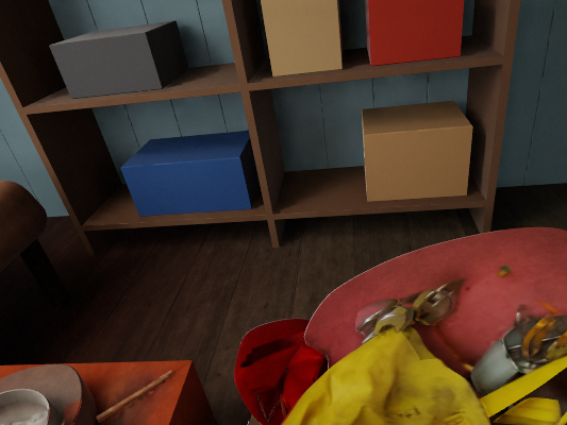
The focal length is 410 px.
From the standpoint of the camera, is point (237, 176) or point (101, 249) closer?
point (237, 176)

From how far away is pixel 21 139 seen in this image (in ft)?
5.780

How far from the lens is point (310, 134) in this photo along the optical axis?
1580 mm

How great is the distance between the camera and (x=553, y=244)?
0.947 metres

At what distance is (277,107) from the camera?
5.060 feet

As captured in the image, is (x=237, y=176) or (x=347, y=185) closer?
(x=237, y=176)

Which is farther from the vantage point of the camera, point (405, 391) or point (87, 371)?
point (87, 371)

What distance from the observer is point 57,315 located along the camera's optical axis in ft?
4.436

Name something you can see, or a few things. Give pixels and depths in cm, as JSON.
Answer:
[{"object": "yellow cloth bag", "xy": [376, 387], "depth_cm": 63.2}, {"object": "thin wooden stick", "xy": [134, 396], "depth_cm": 75.8}]

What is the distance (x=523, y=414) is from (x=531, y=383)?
0.053 metres

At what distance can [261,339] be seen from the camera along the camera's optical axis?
0.888 meters

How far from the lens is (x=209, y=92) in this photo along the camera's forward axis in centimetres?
120.6

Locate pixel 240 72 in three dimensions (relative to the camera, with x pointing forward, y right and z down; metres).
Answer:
(1.163, -0.118, -0.391)

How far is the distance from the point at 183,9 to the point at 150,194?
0.639 metres

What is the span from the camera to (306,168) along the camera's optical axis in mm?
1659

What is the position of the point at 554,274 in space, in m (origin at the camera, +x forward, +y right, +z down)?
(0.851, 0.578, 0.133)

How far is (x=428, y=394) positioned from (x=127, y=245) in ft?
4.314

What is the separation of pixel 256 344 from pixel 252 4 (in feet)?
3.353
